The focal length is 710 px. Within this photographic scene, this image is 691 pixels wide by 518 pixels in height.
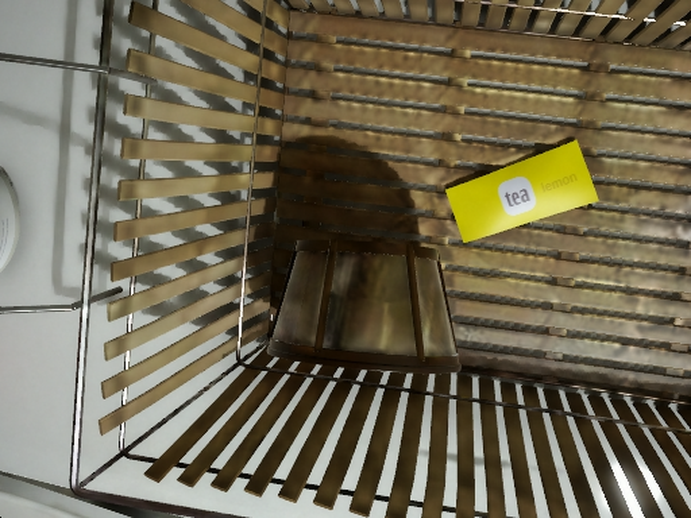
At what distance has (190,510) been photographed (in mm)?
287

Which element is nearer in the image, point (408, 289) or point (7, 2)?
point (408, 289)

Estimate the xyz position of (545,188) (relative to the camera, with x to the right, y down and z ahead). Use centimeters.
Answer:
(9.4, -3.3, 33.4)

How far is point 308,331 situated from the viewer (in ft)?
0.95

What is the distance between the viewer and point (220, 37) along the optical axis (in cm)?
34.6

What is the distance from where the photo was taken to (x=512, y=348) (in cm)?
36.0

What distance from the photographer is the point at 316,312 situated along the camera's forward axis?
29.2cm

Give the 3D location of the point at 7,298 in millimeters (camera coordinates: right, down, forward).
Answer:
(-182, 21, 385)

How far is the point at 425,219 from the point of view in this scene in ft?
1.14

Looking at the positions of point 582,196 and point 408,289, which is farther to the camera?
point 582,196

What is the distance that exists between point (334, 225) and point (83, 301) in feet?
0.43

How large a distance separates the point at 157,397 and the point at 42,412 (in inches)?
4.69

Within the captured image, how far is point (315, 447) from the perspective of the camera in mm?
315

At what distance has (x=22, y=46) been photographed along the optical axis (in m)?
0.36

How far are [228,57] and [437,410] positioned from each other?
18.9cm

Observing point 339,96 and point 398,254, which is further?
point 339,96

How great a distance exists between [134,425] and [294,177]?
6.50 inches
